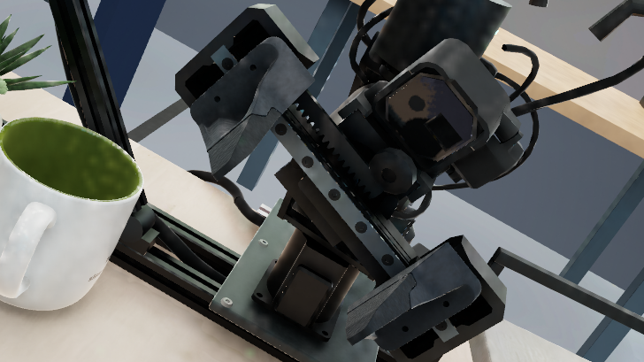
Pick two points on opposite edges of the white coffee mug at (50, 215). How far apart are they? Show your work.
True size ~ 12.8 cm
Edge pixels: (19, 306), (81, 126)
Size in pixels = sqrt((81 - 19)**2 + (306 - 126)**2) = 190 px
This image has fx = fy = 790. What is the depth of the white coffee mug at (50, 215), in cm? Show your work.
Distance from the camera = focal length * true size / size in pixels = 790 * 12.8 / 190 = 53.2 cm
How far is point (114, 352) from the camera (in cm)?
51.5
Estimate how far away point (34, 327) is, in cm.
50.2
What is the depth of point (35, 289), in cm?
49.4
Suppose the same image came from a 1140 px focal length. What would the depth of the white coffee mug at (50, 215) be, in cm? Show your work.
Distance from the camera = focal length * true size / size in pixels = 1140 * 12.8 / 190 = 76.8 cm
